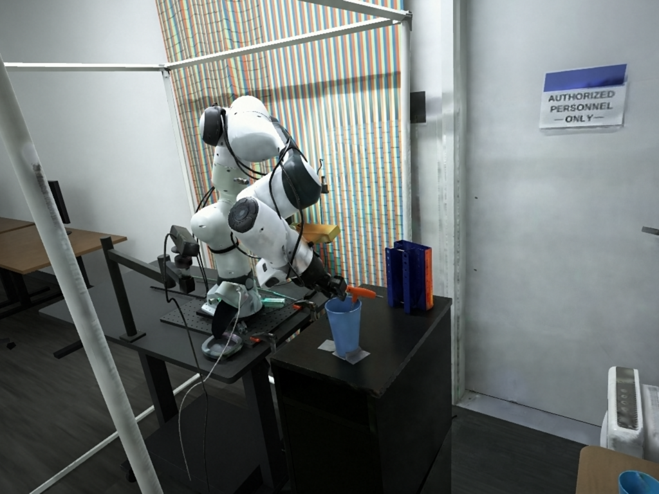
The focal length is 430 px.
- depth to the light blue tall cup near x=341, y=318 (cm): 102
- distance from camera to the dark blue holder near x=401, y=273 (cm): 129
- depth diff point x=323, y=218 - point x=342, y=338 (cm): 119
- real distance the dark blue holder near x=401, y=273 to the light blue tall cup near x=341, y=318 (cm): 34
- point x=33, y=179 range from camera (cm): 60
